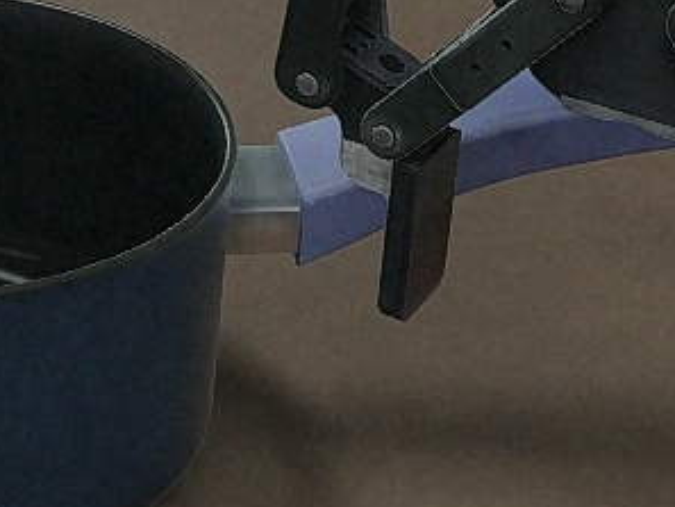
<question>Quick one: depth of the spot at (662,48)?
a. 64.1 centimetres
b. 14.1 centimetres
c. 30.0 centimetres</question>
<answer>a</answer>
<question>From the camera, how far is the spot at (114,294)?
a. 35.5 centimetres
b. 376.6 centimetres
c. 171.4 centimetres
d. 78.0 centimetres</question>
<answer>d</answer>
<question>Ranking the spot at (353,23) and the spot at (69,101) by distance from the camera, which comes out farther?
a. the spot at (69,101)
b. the spot at (353,23)</question>
<answer>a</answer>
<question>How much distance separates the camera from the spot at (87,21)?
a. 46.7 centimetres
b. 12.9 centimetres
c. 24.5 centimetres
d. 89.0 centimetres</question>
<answer>d</answer>
<question>So how far away from us is the spot at (435,112) in this picture?
a. 66.8 centimetres
b. 141.6 centimetres</question>
<answer>a</answer>
<question>What's the camera's distance to the spot at (35,483)?
a. 111.8 centimetres
b. 79.2 centimetres
c. 222.5 centimetres
d. 157.7 centimetres</question>
<answer>b</answer>
<question>Tell me how far it is between the spot at (662,48) and the spot at (35,483).
a. 4.6 centimetres
b. 10.2 centimetres
c. 48.8 centimetres
d. 22.3 centimetres</question>
<answer>d</answer>
